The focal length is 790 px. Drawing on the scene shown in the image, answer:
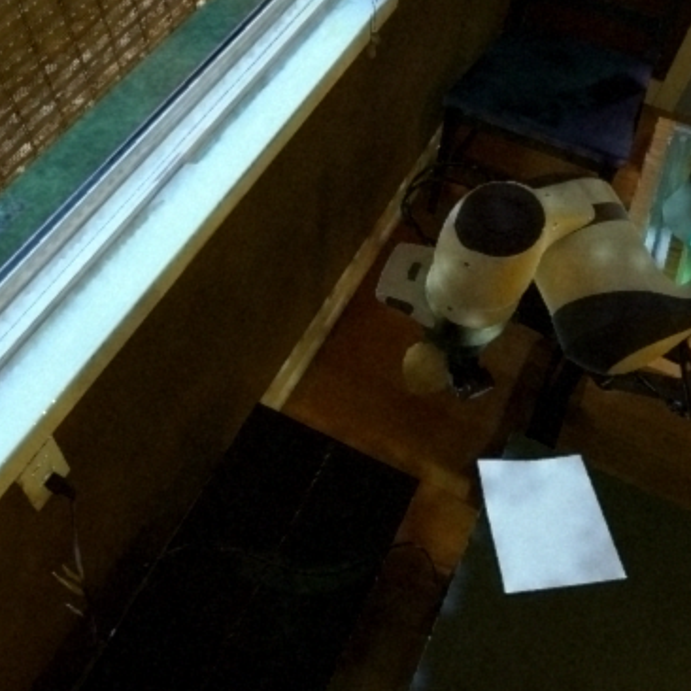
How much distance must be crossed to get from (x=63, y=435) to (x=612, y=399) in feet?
5.01

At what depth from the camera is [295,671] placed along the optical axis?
1.34m

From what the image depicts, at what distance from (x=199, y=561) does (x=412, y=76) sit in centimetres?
127.9

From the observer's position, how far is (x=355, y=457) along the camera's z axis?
5.055ft

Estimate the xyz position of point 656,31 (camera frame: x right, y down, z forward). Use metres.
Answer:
(0.827, -0.845, 2.147)

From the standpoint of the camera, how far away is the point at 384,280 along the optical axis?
0.80 meters

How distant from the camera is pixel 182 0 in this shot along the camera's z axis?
0.93 m

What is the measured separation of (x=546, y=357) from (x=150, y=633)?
1.32m

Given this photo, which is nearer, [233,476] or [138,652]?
[138,652]

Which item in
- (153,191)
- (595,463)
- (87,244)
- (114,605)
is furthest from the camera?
(595,463)

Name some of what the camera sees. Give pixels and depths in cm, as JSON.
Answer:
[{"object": "white paper sheet", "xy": [559, 531], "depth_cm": 118.9}, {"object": "chair", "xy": [520, 99], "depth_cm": 210.3}]

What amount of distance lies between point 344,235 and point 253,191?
2.310 feet

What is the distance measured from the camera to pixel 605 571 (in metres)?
1.17

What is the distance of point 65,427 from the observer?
110.1 centimetres

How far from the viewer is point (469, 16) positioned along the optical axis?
7.434 ft

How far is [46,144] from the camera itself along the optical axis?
2.671 feet

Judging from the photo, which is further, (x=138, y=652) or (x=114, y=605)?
(x=114, y=605)

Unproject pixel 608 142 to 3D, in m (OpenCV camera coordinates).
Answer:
(0.658, -0.515, 2.032)
